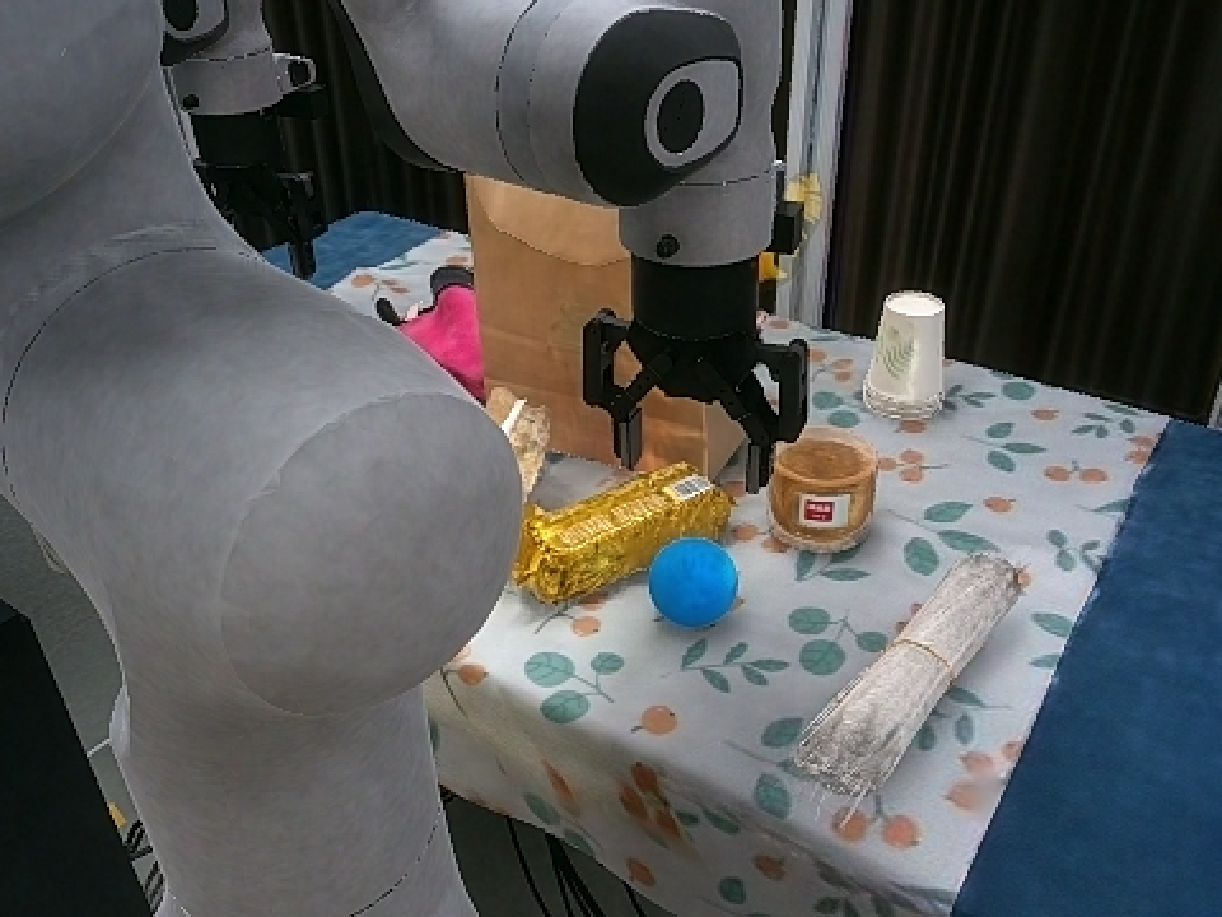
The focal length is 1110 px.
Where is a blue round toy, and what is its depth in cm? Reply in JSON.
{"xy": [686, 584], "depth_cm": 74.7}
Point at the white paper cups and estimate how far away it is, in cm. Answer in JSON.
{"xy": [892, 365], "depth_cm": 100.0}
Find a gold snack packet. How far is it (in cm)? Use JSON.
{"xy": [574, 566], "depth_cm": 79.2}
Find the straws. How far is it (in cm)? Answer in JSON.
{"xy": [843, 765], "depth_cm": 61.9}
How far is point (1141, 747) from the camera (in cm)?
68.7
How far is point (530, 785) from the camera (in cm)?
77.4
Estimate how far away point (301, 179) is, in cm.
100.6
